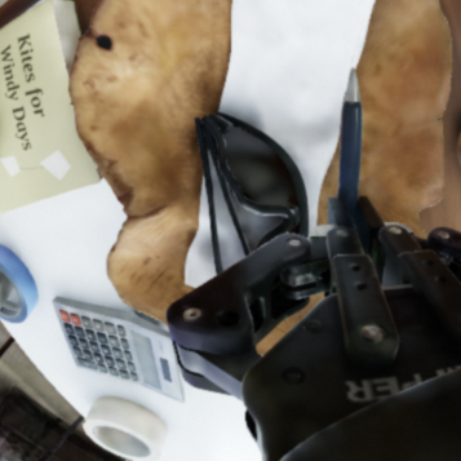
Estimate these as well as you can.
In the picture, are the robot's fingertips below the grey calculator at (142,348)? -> No.
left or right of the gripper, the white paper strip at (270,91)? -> left
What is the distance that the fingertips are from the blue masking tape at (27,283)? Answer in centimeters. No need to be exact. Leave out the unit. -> 32
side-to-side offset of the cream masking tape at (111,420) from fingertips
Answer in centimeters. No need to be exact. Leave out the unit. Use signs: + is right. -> -23
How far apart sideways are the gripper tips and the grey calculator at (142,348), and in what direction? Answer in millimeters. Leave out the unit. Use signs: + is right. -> -161
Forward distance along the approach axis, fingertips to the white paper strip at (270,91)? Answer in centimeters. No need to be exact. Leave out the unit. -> 7
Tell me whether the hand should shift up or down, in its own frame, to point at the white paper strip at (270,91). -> up
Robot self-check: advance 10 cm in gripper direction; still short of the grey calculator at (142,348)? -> No.
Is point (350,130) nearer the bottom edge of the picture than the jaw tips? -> No.
